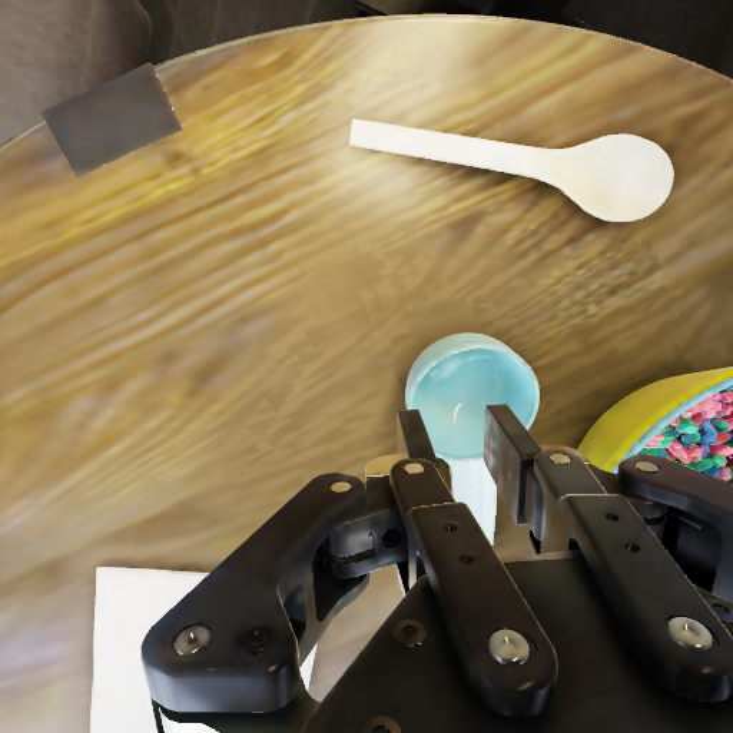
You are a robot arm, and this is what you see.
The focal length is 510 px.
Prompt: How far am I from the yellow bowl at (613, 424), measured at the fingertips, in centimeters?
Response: 11 centimetres.

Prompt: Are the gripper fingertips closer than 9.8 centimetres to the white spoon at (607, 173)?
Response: No.

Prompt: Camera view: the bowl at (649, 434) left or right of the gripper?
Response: Right.

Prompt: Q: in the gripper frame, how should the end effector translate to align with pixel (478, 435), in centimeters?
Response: Right 3 centimetres and down 4 centimetres.

